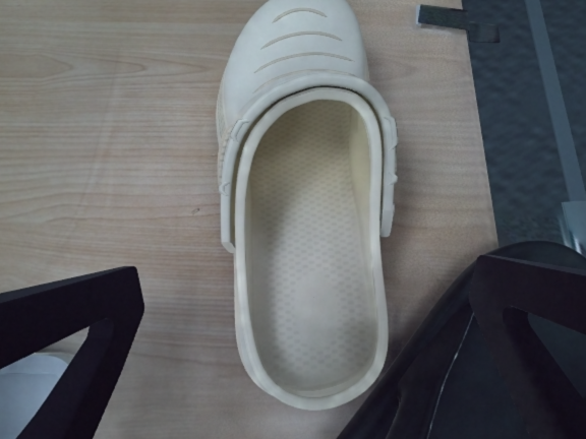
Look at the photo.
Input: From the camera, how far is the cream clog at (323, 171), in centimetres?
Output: 22.0 cm or so.
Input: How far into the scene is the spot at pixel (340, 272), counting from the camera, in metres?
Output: That's 0.195 m.
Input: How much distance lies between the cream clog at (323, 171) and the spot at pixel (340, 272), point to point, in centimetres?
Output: My estimate is 6.7 cm.
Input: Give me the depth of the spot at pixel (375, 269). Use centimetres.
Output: 16.8 cm or so.
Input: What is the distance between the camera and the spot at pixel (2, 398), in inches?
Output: Depth: 7.8 in.
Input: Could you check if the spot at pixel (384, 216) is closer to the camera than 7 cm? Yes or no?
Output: No
